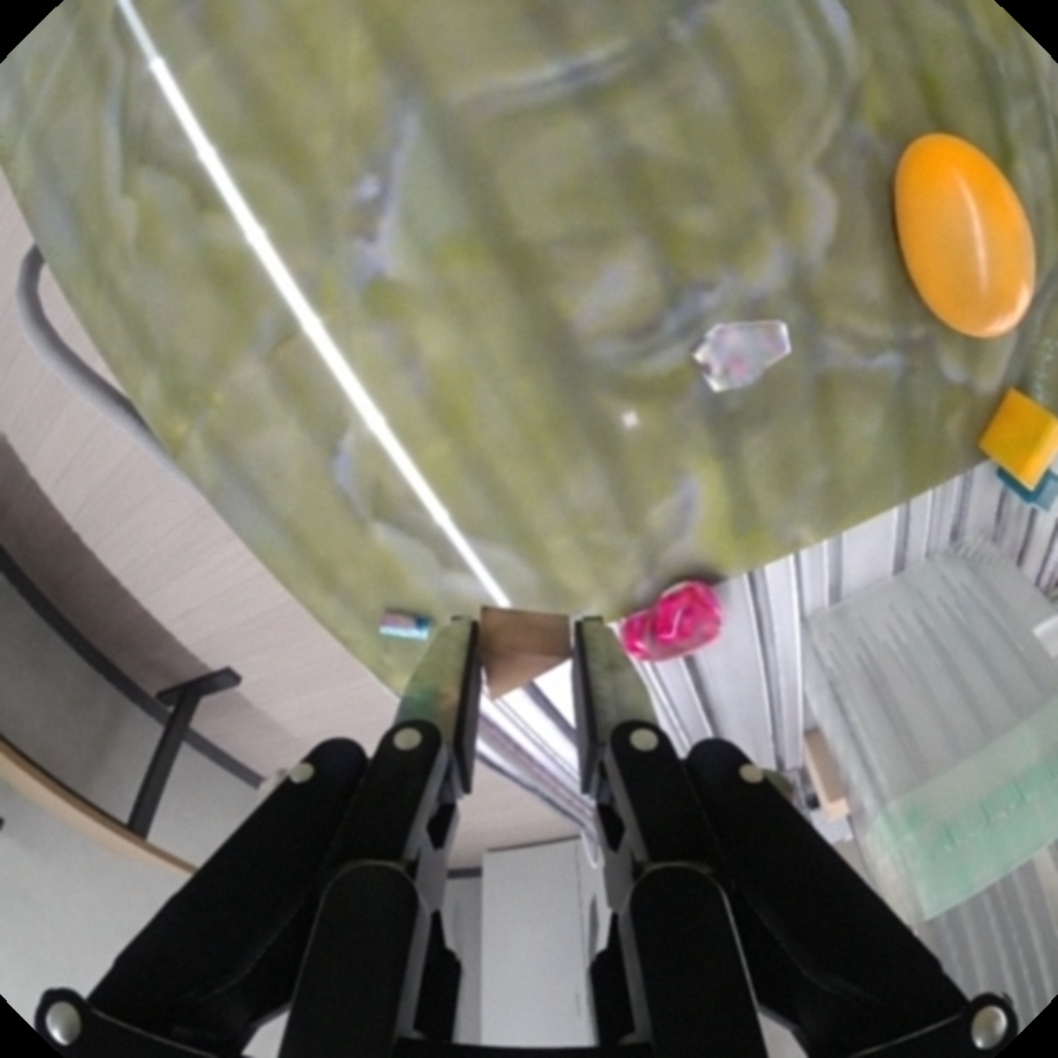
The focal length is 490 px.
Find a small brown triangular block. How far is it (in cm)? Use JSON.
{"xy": [515, 635], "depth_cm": 10.6}
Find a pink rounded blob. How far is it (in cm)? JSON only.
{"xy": [655, 635], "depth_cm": 18.8}
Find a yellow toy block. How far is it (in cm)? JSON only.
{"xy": [1015, 427], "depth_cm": 13.2}
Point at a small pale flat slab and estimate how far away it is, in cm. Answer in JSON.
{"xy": [723, 358], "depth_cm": 13.2}
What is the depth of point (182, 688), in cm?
147.3
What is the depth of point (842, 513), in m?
0.17
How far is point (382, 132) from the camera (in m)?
0.10
